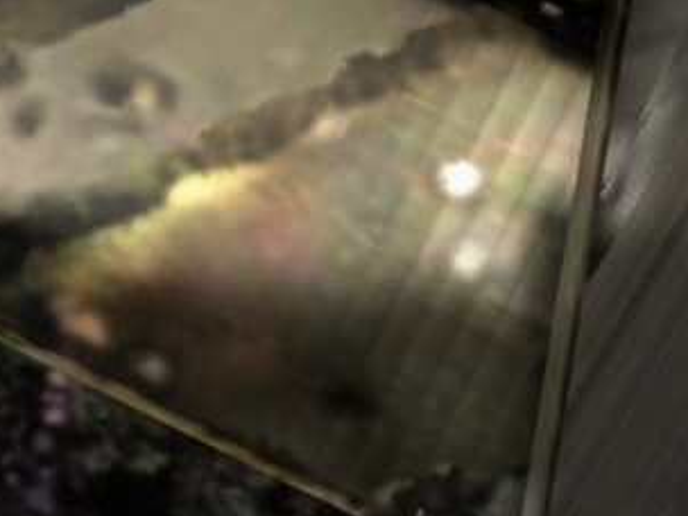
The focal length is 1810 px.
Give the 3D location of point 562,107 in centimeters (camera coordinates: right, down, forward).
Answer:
(1.9, -1.3, 15.7)

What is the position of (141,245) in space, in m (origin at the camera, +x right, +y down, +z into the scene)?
(-0.017, -0.001, 0.154)

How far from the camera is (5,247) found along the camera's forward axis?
0.15 metres

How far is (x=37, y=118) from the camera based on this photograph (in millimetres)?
152

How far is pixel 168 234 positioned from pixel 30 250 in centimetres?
1.2

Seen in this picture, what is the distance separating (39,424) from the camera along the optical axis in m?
0.17

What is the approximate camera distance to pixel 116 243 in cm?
15.4

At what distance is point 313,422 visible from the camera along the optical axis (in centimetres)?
15.6

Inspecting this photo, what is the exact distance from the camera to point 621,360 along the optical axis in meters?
0.15

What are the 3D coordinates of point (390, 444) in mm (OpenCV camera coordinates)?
(4, 16, 157)

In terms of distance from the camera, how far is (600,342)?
151 millimetres

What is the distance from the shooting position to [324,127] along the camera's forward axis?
6.10 inches

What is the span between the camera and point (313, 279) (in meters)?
0.16
